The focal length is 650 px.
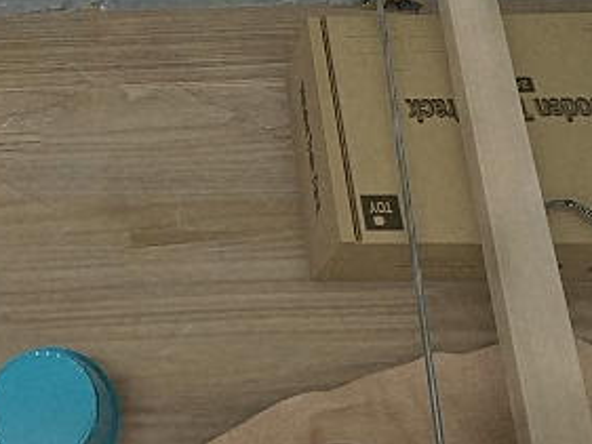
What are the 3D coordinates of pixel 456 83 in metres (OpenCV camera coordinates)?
(0.080, -0.075, 0.392)

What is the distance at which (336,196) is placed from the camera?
35.6 cm

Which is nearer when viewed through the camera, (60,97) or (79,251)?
(79,251)

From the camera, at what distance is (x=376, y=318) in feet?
1.316

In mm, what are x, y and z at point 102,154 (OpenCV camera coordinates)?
(-123, -43, 404)

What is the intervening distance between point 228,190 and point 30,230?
12.6cm

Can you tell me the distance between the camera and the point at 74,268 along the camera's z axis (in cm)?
36.9

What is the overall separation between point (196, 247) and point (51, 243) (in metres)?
0.088

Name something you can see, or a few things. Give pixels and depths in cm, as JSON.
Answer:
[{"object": "long wooden beam", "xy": [542, 358], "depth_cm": 33.2}]

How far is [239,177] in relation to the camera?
419 millimetres

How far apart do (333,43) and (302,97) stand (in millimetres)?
37

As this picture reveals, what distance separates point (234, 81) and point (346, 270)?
153mm

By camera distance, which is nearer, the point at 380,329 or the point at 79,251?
the point at 79,251

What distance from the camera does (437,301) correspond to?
41.4 cm

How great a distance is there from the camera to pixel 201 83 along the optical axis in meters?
0.443

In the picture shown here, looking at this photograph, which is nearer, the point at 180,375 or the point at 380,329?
the point at 180,375

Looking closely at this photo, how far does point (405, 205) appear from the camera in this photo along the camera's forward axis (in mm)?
353

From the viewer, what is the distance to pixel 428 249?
36.7 centimetres
